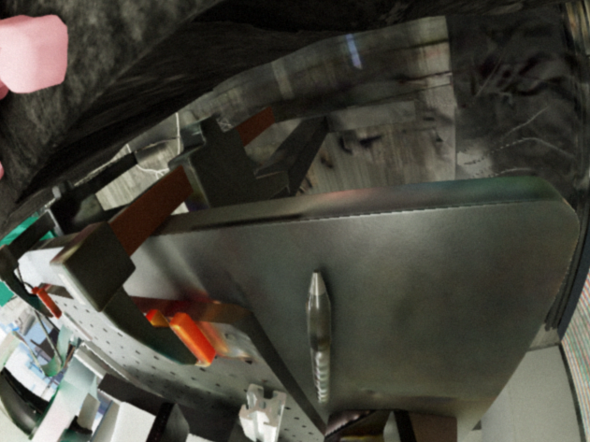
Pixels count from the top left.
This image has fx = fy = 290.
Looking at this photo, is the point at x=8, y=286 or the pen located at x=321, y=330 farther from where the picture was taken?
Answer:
point at x=8, y=286
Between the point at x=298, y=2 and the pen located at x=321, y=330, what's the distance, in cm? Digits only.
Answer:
15.8
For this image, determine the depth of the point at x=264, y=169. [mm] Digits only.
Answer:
575
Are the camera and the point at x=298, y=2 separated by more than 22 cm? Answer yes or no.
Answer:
no
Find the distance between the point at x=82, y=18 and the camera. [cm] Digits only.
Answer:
9.1
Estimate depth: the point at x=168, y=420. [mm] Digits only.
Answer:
84
